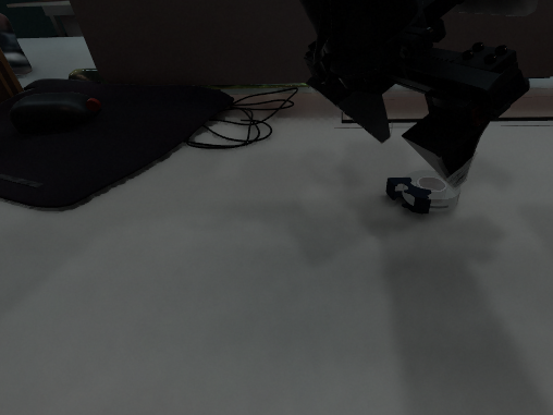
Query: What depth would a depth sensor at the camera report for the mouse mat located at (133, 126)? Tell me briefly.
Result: About 454mm from the camera.
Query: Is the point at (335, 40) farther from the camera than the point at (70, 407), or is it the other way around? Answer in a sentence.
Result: The point at (70, 407) is further away.
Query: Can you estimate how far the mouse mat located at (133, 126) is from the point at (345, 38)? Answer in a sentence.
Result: They're about 370mm apart.
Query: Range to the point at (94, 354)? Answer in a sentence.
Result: The point at (94, 354) sits about 211mm away.
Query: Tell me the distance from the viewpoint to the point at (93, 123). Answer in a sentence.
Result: The depth is 475mm.
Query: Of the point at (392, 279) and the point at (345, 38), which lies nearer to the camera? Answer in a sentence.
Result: The closer one is the point at (345, 38).
